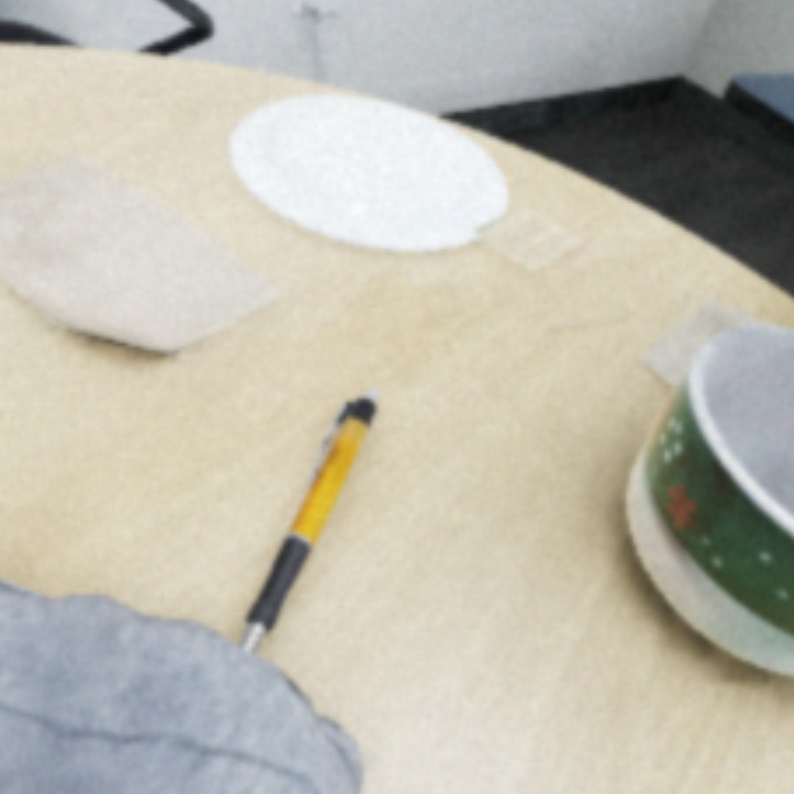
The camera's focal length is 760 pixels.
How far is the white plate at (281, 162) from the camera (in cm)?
49.5
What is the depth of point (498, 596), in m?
0.295
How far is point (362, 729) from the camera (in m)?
0.248
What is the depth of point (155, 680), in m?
0.213
